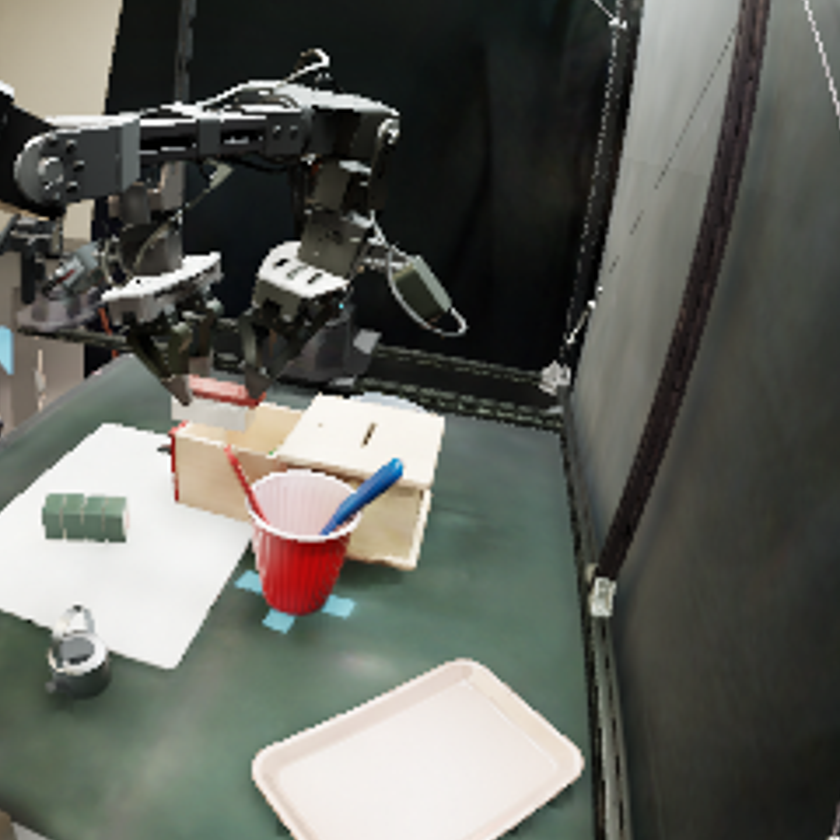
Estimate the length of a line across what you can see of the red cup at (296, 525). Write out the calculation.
Real size ~ 12.7 cm
Opposite edges: (267, 601), (317, 472)
Apparent size = sqrt((317 - 267)**2 + (601 - 472)**2) = 138 px
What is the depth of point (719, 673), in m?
0.368
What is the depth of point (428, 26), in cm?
99.2
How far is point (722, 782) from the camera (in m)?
0.314
